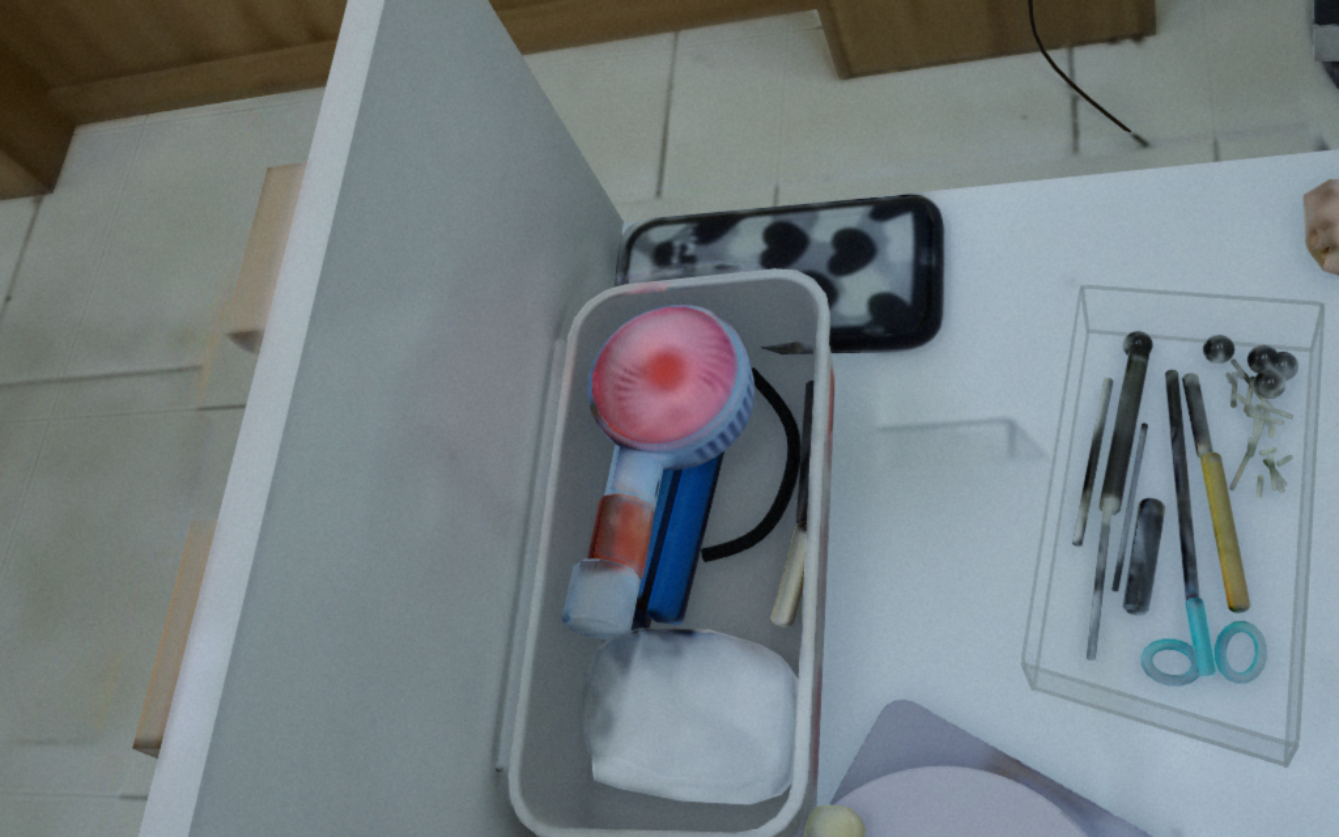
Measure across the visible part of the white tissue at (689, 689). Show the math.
Actual span ≈ 6.6 cm
Edge pixels: (684, 801), (693, 629)
Span in the image = sqrt((693 - 684)^2 + (801 - 629)^2) = 172 px
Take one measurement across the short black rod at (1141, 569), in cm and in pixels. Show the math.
Actual span ≈ 4.7 cm
Edge pixels: (1135, 615), (1152, 498)
Span in the image = sqrt((1152 - 1135)^2 + (615 - 498)^2) = 118 px
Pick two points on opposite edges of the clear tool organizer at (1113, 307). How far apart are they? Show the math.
Actual span ≈ 9.8 cm
Edge pixels: (1043, 515), (1311, 534)
Span in the image = sqrt((1311 - 1043)^2 + (534 - 515)^2) = 269 px
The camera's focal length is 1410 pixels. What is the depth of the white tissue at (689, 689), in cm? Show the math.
Distance from the camera = focal length * actual span / span in the image = 1410 * 6.6 / 172 = 54.1 cm
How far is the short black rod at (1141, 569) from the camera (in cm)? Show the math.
Distance from the camera = focal length * actual span / span in the image = 1410 * 4.7 / 118 = 56.2 cm
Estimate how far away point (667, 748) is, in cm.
53.2
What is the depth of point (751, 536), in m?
0.596
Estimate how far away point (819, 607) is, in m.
0.559
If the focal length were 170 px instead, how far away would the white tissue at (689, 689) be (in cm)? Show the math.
Distance from the camera = focal length * actual span / span in the image = 170 * 6.6 / 172 = 6.5 cm
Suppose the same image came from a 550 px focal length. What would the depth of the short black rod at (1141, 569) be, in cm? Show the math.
Distance from the camera = focal length * actual span / span in the image = 550 * 4.7 / 118 = 21.9 cm
